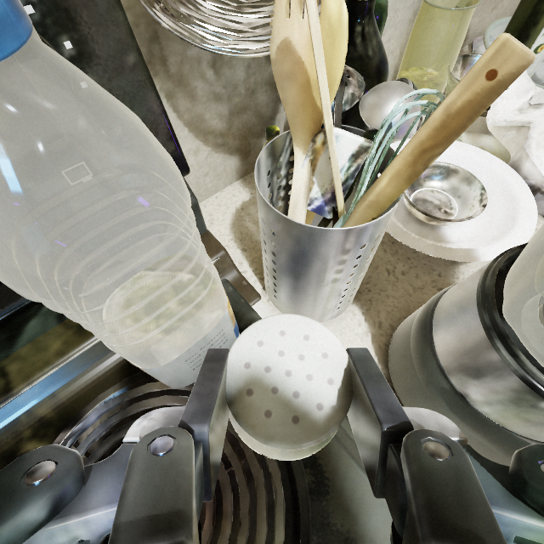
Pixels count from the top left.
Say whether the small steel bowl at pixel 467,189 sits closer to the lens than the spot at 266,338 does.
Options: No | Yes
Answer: No
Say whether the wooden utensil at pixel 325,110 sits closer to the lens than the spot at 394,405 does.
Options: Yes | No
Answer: No
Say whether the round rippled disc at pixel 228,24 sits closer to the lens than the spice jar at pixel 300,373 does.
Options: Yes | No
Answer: No
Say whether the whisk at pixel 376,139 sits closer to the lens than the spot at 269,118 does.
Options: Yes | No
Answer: Yes
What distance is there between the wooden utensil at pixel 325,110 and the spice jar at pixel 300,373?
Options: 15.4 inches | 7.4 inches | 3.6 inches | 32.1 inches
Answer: 7.4 inches
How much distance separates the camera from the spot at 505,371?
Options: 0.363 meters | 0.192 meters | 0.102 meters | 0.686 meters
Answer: 0.192 meters
